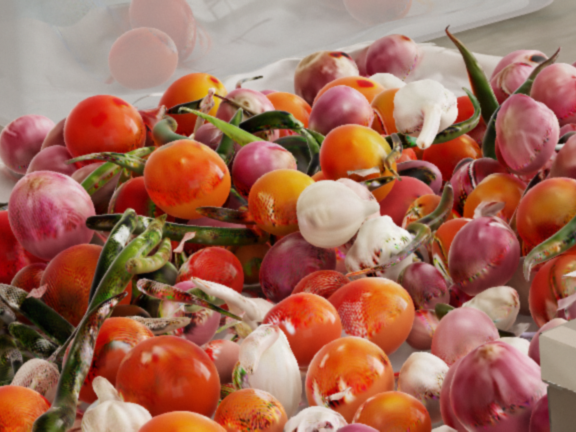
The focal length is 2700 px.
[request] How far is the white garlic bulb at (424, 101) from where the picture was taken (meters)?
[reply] 1.57 metres
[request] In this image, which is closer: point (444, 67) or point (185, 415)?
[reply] Point (185, 415)
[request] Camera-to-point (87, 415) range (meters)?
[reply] 1.34 metres
